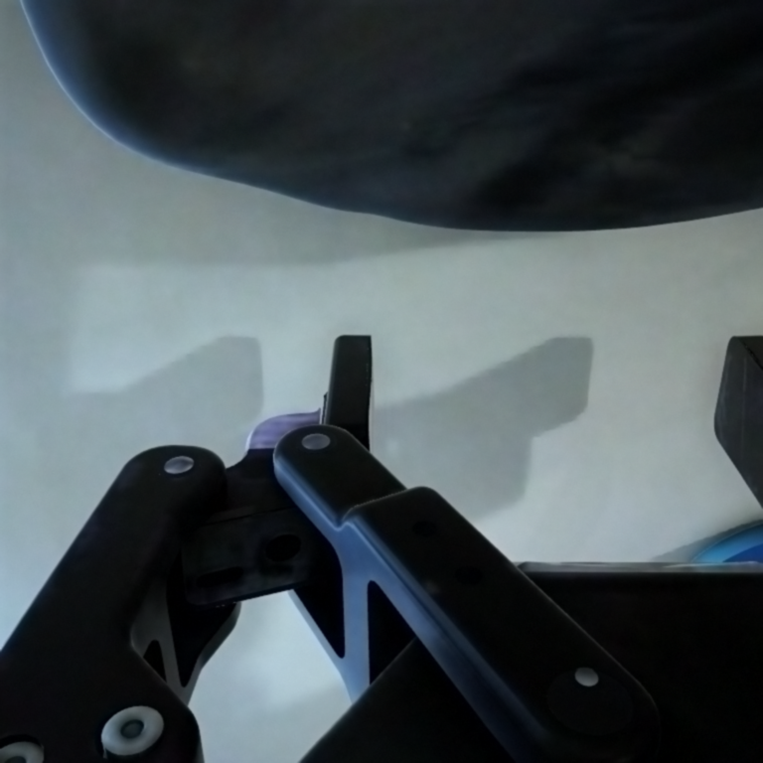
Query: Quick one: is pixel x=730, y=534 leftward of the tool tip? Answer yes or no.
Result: No
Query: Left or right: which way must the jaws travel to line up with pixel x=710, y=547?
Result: Right for pixel x=710, y=547.
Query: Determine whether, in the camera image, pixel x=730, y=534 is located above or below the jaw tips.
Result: Pixel x=730, y=534 appears below the jaw tips in the camera image.
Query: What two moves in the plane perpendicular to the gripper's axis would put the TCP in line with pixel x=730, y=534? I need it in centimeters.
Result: You'd move 5.7 cm to the right and 5.9 cm down.
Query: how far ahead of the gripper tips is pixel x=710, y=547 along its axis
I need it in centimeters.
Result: 2.0 cm in the pointing direction.
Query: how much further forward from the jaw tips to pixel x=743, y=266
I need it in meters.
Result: Approx. 0.022 m.
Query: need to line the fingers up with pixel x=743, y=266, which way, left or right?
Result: right
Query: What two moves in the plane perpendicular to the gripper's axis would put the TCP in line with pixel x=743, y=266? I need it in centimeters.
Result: To line the gripper up with pixel x=743, y=266 in its own frame, it should move 4.6 cm to the right and 1.4 cm up.
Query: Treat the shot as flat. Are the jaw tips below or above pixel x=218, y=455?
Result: In the shot, the jaw tips are above pixel x=218, y=455.
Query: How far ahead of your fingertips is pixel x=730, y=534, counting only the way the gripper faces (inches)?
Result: I'd say 0.9 in.
